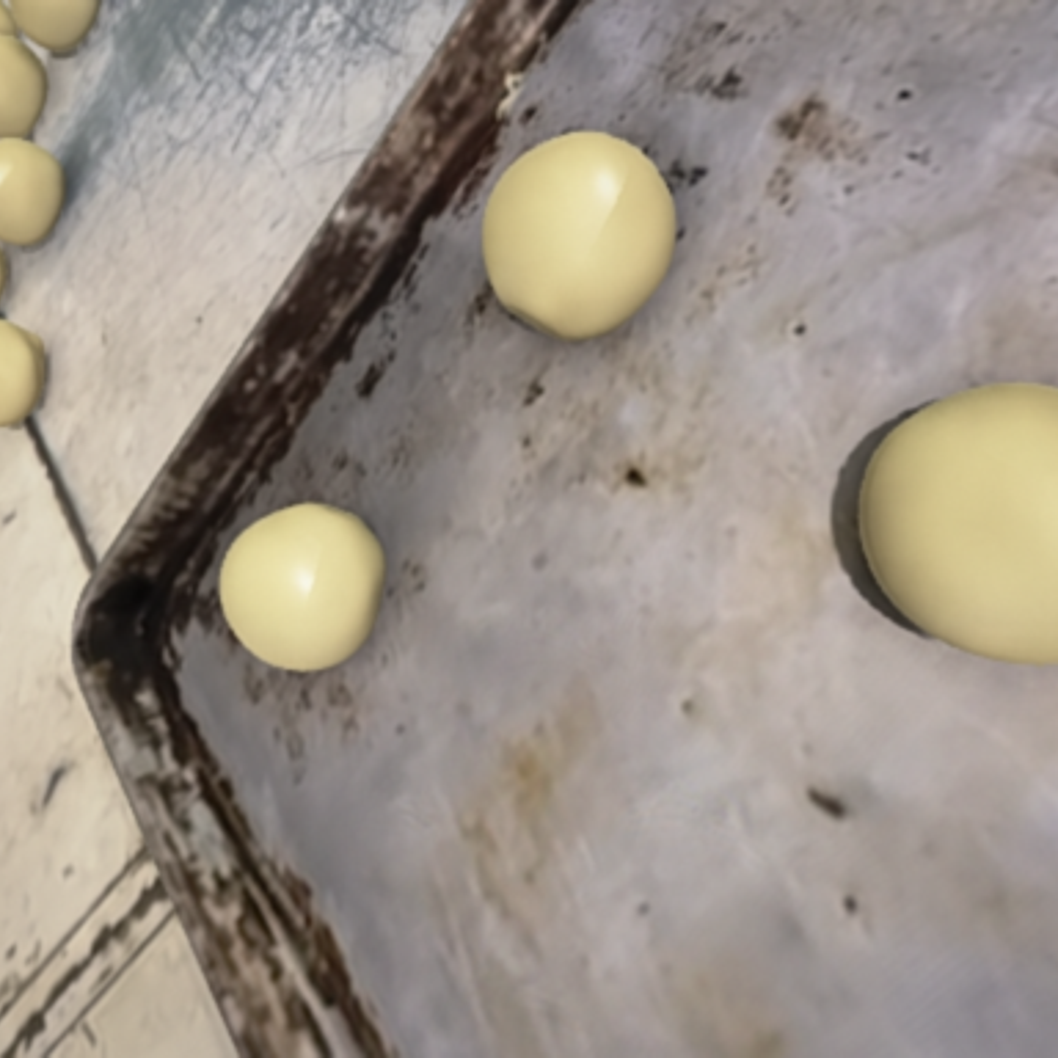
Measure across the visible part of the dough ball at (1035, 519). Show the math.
Actual size: about 5.6 cm
Opposite edges: (1035, 383), (1035, 664)
Apparent size = 664 - 383 = 281 px
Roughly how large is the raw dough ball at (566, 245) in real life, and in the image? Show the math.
Actual size: about 5.7 cm
Opposite edges: (504, 308), (649, 163)
Apparent size = sqrt((649 - 504)^2 + (308 - 163)^2) = 205 px
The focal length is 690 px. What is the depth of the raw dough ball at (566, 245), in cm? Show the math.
Distance from the camera = focal length * actual size / apparent size = 690 * 5.7 / 205 = 19.2 cm
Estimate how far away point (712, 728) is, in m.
0.18
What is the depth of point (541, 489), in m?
0.22
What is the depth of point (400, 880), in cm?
22.3
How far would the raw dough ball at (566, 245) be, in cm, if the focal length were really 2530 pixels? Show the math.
Distance from the camera = focal length * actual size / apparent size = 2530 * 5.7 / 205 = 70.3 cm
